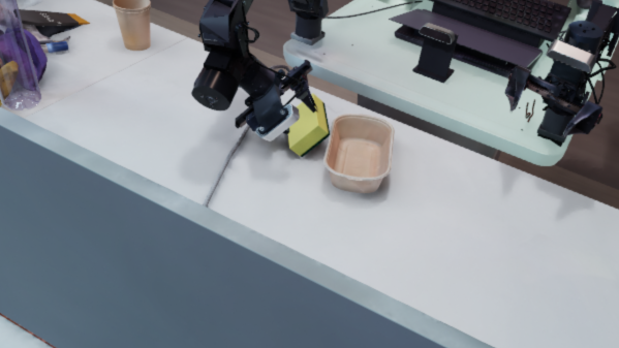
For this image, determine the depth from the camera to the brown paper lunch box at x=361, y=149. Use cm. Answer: 110.0 centimeters.
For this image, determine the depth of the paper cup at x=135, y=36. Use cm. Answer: 130.6 centimeters.
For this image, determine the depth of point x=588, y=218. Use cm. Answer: 98.5 centimeters.
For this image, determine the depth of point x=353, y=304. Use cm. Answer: 39.8 centimeters.
